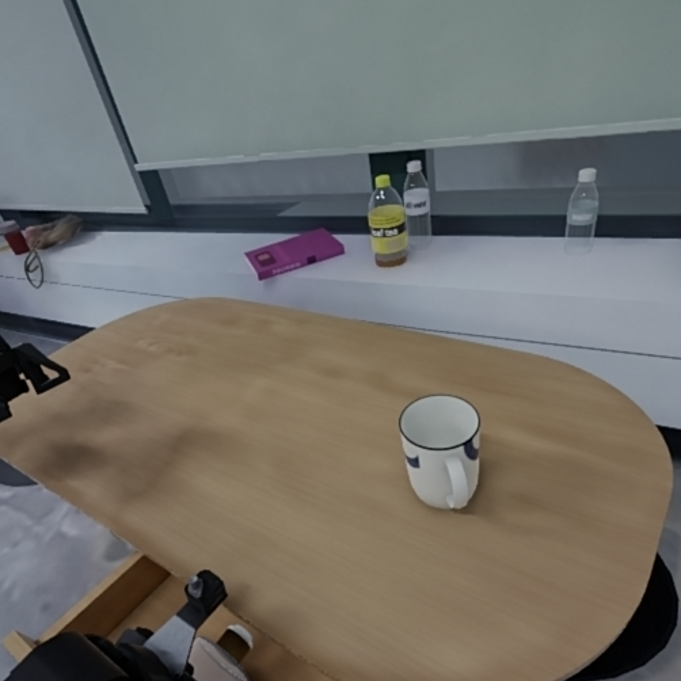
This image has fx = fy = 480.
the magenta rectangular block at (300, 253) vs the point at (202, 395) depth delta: 564 millimeters
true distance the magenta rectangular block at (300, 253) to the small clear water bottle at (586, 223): 683 millimeters
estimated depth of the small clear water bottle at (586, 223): 1037 millimeters
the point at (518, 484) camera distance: 505 millimeters
